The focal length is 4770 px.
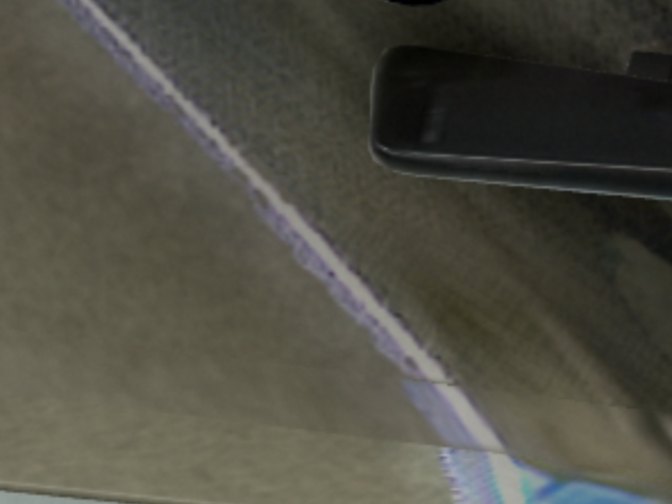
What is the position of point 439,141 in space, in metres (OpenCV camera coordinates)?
(0.012, -0.013, 0.572)

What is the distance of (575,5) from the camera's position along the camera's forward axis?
0.60m

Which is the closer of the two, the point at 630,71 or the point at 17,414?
the point at 630,71

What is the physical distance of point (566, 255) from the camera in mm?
615

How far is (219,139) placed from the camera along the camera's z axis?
2.032ft

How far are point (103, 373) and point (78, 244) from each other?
18 mm

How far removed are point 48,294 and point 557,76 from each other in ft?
0.28

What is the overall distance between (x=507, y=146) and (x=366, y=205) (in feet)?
0.17

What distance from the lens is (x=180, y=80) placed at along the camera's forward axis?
0.62m

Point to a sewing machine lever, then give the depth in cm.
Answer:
[448, 94], 58.5 cm

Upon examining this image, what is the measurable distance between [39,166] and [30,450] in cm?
3.7

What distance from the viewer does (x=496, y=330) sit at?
0.62 m

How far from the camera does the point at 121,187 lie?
2.057 ft

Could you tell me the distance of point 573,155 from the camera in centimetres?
56.8

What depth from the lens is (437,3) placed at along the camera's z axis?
582 millimetres

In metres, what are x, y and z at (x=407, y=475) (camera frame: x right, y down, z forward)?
(0.009, 0.029, 0.621)
